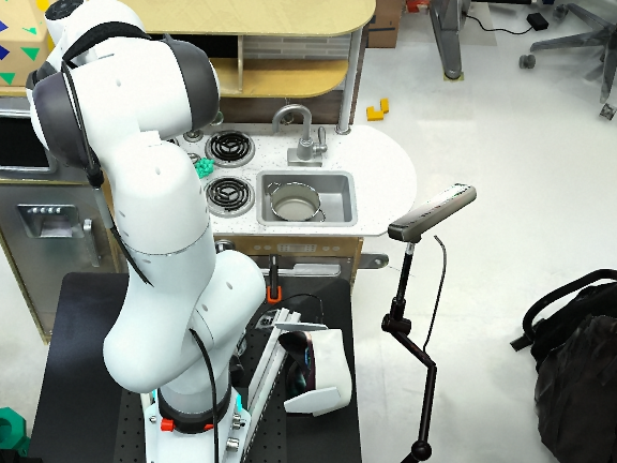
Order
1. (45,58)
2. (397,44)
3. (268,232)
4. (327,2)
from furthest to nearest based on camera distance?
(397,44)
(268,232)
(327,2)
(45,58)

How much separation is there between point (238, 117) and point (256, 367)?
2.747ft

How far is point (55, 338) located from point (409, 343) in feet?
2.25

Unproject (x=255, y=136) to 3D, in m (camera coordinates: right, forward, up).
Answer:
(-0.145, 1.989, 0.258)

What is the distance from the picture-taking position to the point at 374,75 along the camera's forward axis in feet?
10.01

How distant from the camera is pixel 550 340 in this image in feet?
7.23

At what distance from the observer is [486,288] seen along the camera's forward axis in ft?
7.97

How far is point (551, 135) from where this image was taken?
2900 millimetres

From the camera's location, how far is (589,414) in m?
1.92

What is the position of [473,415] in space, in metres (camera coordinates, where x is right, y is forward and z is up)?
(0.480, 2.149, -0.534)

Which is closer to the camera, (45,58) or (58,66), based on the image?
(58,66)

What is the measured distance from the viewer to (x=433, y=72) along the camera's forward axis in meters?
3.09

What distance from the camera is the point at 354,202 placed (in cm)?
186.7

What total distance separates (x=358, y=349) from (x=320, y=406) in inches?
41.09

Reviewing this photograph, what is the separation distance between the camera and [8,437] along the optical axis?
1.86 metres

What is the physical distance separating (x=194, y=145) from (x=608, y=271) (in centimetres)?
117.1

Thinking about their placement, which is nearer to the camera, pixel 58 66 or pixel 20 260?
pixel 58 66
